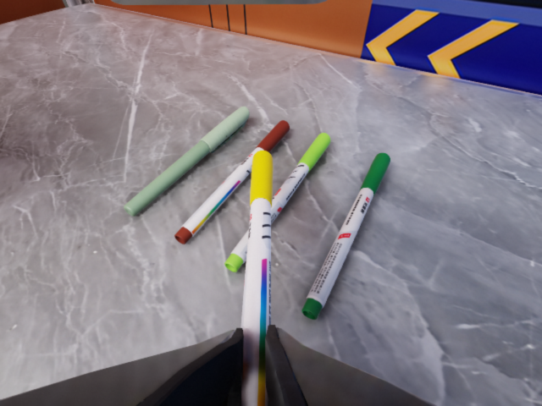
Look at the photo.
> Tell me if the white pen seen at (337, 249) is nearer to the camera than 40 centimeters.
yes
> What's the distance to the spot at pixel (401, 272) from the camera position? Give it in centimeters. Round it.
18 centimeters
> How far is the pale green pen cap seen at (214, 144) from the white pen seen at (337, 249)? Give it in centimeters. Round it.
14 centimeters
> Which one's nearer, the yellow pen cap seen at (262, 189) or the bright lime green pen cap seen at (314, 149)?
the yellow pen cap
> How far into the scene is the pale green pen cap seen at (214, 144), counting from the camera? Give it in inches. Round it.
10 inches
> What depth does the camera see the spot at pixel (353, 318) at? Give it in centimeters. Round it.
16 centimeters
